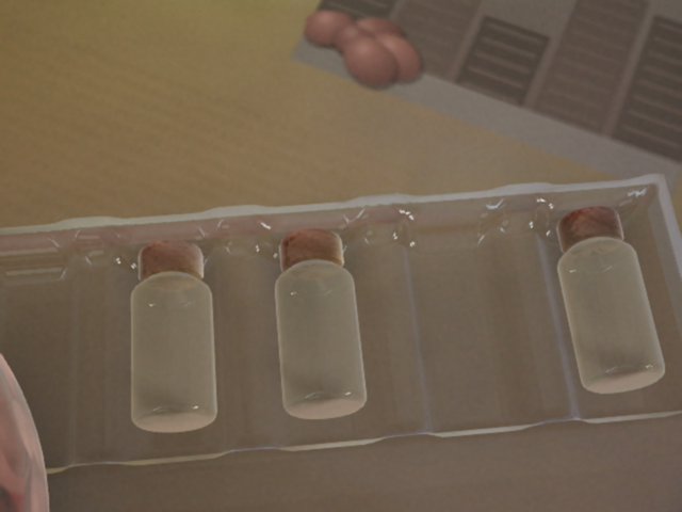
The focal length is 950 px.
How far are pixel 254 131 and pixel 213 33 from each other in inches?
1.39

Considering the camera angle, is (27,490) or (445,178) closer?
(27,490)

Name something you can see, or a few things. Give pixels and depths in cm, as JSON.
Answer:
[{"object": "translucent vial", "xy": [324, 320], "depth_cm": 20.9}]

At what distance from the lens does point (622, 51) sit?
0.895 feet

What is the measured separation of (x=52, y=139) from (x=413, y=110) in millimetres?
99

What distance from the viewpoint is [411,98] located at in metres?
0.265

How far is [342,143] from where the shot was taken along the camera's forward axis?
258 mm

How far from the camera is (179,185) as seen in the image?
0.826 ft

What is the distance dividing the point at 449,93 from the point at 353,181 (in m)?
0.039

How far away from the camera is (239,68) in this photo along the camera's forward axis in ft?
0.879

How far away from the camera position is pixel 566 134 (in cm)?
26.1

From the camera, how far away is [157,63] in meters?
0.268

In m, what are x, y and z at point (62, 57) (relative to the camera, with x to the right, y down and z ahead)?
(-0.079, -0.056, 0.269)

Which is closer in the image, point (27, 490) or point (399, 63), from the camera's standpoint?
point (27, 490)

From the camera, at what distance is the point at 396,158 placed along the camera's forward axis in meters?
0.256

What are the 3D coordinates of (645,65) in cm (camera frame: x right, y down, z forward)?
(8.7, -5.4, 27.1)

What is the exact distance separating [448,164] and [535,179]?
24 mm

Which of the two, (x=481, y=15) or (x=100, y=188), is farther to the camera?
(x=481, y=15)
